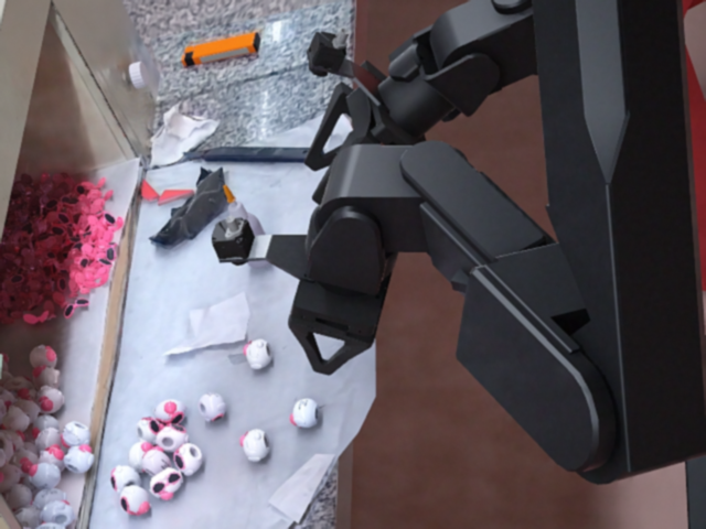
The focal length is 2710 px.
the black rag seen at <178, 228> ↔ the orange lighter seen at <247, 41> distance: 0.27 metres
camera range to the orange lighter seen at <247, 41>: 2.65 metres
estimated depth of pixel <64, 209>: 2.55 metres
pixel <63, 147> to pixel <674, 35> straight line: 0.94 metres
